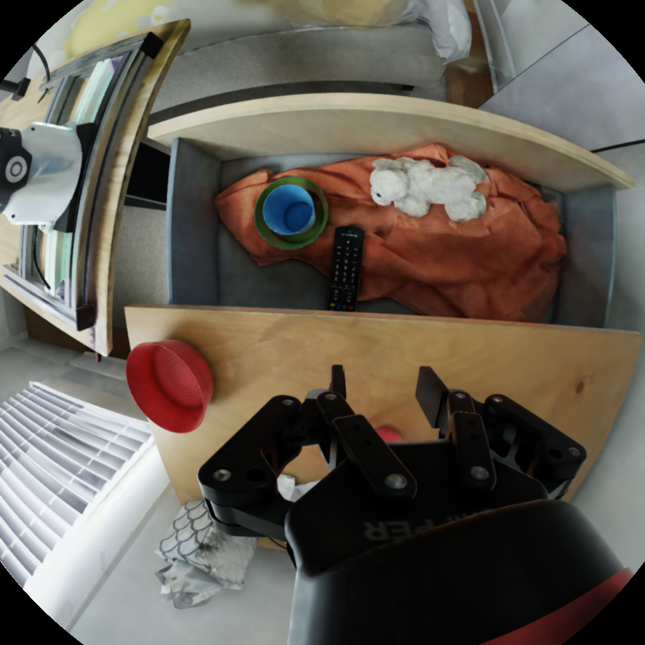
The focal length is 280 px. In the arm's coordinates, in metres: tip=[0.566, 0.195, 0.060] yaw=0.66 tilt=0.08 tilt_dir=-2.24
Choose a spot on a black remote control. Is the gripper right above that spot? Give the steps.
Black remote control: at (349, 284)
Where the gripper would land: (370, 326)
Gap right in the image ≈ -0.025 m
Gap up in the image ≈ 0.018 m
Image right, in the arm's axes = (cos(yaw), sin(yaw)) = (cos(0.66), sin(0.66)) = (0.790, 0.613)
Image up, in the arm's axes = (-sin(yaw), cos(yaw)) = (-0.613, 0.790)
Move = gap right × image right + gap up × image up = -0.025 × (0.790, 0.613) + 0.018 × (-0.613, 0.790) = (-0.031, -0.001) m
New position = tip + move = (0.566, 0.195) + (-0.031, -0.001) = (0.535, 0.194) m
Length of the move = √((-0.031)² + (-0.001)²) = 0.031 m
Lined up (within 0.02 m)? 0.031 ≥ 0.02, so no
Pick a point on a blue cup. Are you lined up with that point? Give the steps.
Blue cup: at (288, 206)
Where the gripper would land: (370, 326)
Gap right in the image ≈ -0.135 m
Gap up in the image ≈ 0.150 m
Image right, in the arm's axes = (cos(yaw), sin(yaw)) = (cos(0.66), sin(0.66)) = (0.790, 0.613)
Image up, in the arm's axes = (-sin(yaw), cos(yaw)) = (-0.613, 0.790)
Move = gap right × image right + gap up × image up = -0.135 × (0.790, 0.613) + 0.150 × (-0.613, 0.790) = (-0.199, 0.036) m
New position = tip + move = (0.566, 0.195) + (-0.199, 0.036) = (0.367, 0.231) m
Length of the move = √((-0.199)² + 0.036²) = 0.202 m
Lined up (within 0.02 m)? 0.202 ≥ 0.02, so no
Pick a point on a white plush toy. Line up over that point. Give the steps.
White plush toy: at (422, 187)
Where the gripper would land: (370, 326)
Gap right in the image ≈ 0.079 m
Gap up in the image ≈ 0.178 m
Image right, in the arm's axes = (cos(yaw), sin(yaw)) = (cos(0.66), sin(0.66)) = (0.790, 0.613)
Image up, in the arm's axes = (-sin(yaw), cos(yaw)) = (-0.613, 0.790)
Move = gap right × image right + gap up × image up = 0.079 × (0.790, 0.613) + 0.178 × (-0.613, 0.790) = (-0.047, 0.189) m
New position = tip + move = (0.566, 0.195) + (-0.047, 0.189) = (0.519, 0.384) m
Length of the move = √((-0.047)² + 0.189²) = 0.195 m
Lined up already (within 0.02 m)? 0.195 ≥ 0.02, so no
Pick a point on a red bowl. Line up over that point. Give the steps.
Red bowl: at (165, 383)
Where the gripper would land: (370, 326)
Gap right in the image ≈ -0.261 m
Gap up in the image ≈ -0.097 m
Image right, in the arm's axes = (cos(yaw), sin(yaw)) = (cos(0.66), sin(0.66)) = (0.790, 0.613)
Image up, in the arm's axes = (-sin(yaw), cos(yaw)) = (-0.613, 0.790)
Move = gap right × image right + gap up × image up = -0.261 × (0.790, 0.613) + (-0.097) × (-0.613, 0.790) = (-0.147, -0.237) m
New position = tip + move = (0.566, 0.195) + (-0.147, -0.237) = (0.419, -0.042) m
Length of the move = √((-0.147)² + (-0.237)²) = 0.279 m
Lined up already (within 0.02 m)? 0.279 ≥ 0.02, so no
